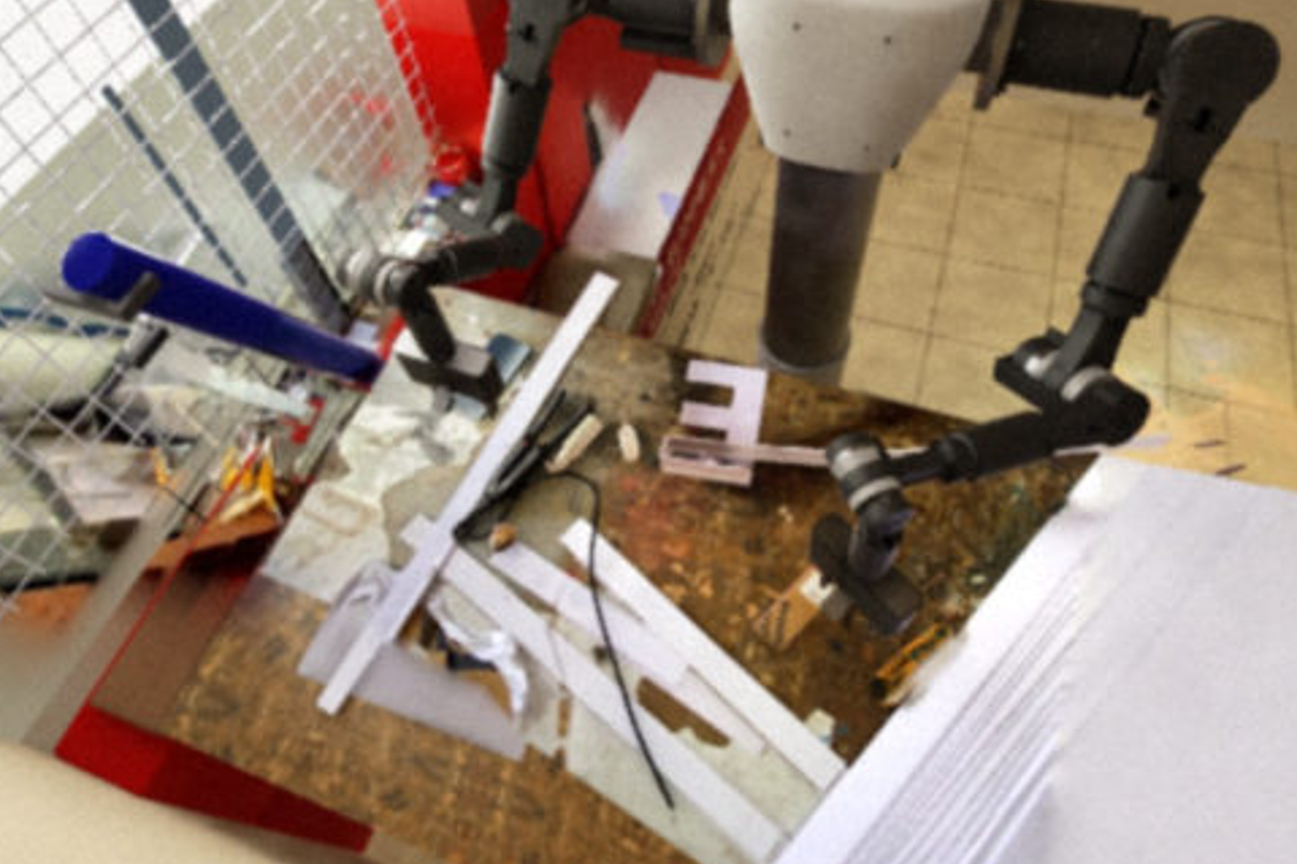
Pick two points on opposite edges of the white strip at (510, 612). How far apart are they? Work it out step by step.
Actual size: about 36.6 cm
Edges: (444, 552), (630, 721)
Apparent size = sqrt((630 - 444)^2 + (721 - 552)^2) = 251 px
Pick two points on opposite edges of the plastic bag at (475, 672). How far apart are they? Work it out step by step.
Actual size: about 22.7 cm
Edges: (385, 636), (530, 694)
Apparent size = sqrt((530 - 385)^2 + (694 - 636)^2) = 156 px
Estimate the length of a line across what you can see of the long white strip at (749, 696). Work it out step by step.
Actual size: about 43.1 cm
Edges: (596, 549), (833, 777)
Apparent size = sqrt((833 - 596)^2 + (777 - 549)^2) = 329 px
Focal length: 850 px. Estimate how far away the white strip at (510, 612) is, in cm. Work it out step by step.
Distance = focal length * actual size / apparent size = 850 * 36.6 / 251 = 123.9 cm
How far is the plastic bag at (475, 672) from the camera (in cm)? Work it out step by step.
Distance = focal length * actual size / apparent size = 850 * 22.7 / 156 = 123.7 cm
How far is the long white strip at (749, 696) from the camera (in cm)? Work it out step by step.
Distance = focal length * actual size / apparent size = 850 * 43.1 / 329 = 111.4 cm
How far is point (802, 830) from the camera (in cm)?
103.5
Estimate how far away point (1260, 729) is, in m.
1.04
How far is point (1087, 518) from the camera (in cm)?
123.2
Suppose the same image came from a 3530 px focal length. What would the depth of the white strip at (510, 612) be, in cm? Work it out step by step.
Distance = focal length * actual size / apparent size = 3530 * 36.6 / 251 = 514.7 cm
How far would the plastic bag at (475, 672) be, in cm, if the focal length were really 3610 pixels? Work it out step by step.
Distance = focal length * actual size / apparent size = 3610 * 22.7 / 156 = 525.3 cm
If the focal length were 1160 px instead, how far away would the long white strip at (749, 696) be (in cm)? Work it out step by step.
Distance = focal length * actual size / apparent size = 1160 * 43.1 / 329 = 152.0 cm
